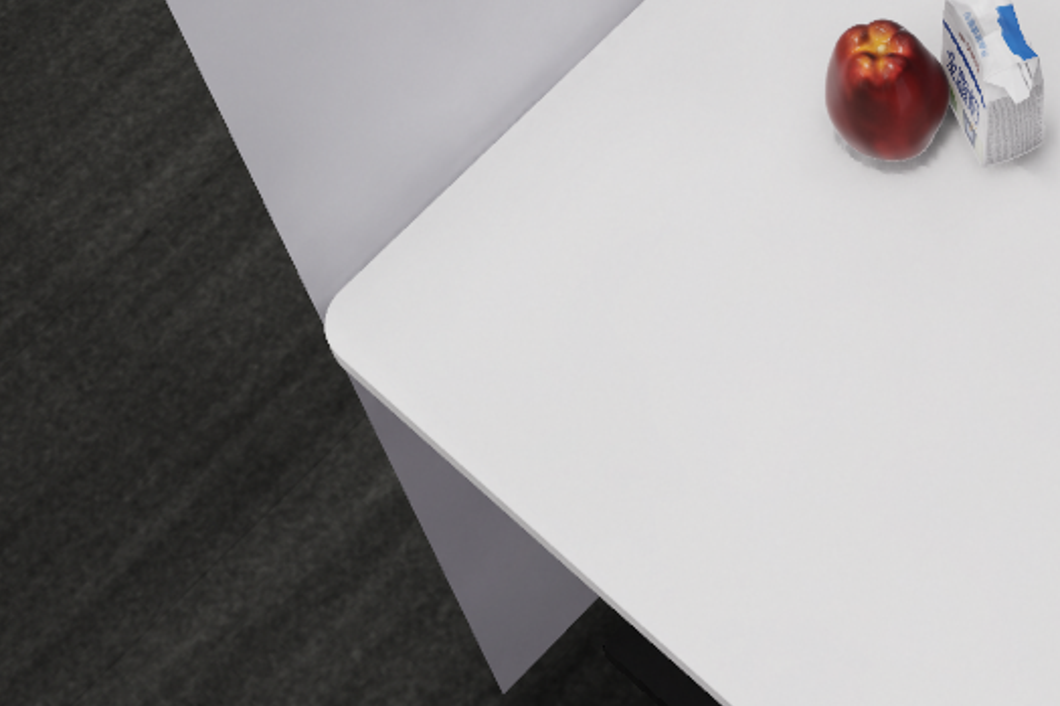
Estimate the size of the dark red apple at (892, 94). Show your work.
Physical size ≈ 7.6 cm
Edges: (828, 62), (942, 119)
Size in pixels = √((942 − 828)² + (119 − 62)²) = 127 px
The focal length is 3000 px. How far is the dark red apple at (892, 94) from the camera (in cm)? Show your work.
Distance from the camera = focal length × physical size ÷ size in pixels = 3000 × 7.6 ÷ 127 = 179.5 cm
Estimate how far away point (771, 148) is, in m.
1.801
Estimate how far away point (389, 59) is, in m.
1.674
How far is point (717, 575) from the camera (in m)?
1.661
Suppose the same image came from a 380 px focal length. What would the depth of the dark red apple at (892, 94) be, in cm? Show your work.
Distance from the camera = focal length × physical size ÷ size in pixels = 380 × 7.6 ÷ 127 = 22.7 cm
